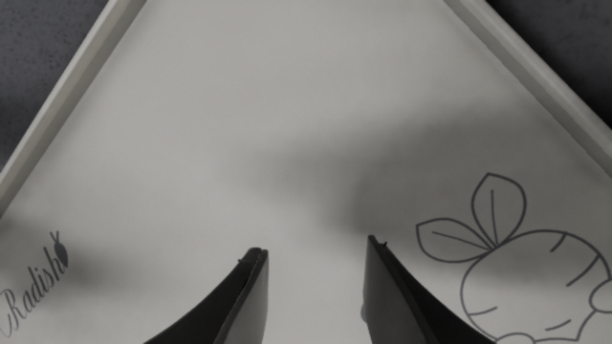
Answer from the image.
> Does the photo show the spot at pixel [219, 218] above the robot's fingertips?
Yes
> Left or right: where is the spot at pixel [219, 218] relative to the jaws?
Left
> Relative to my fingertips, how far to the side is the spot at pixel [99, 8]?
107 mm to the left
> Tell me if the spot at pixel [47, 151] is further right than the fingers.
No
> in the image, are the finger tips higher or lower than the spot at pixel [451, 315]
Higher
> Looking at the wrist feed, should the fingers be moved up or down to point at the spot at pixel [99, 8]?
Up
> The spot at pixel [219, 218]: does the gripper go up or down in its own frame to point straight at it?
Down
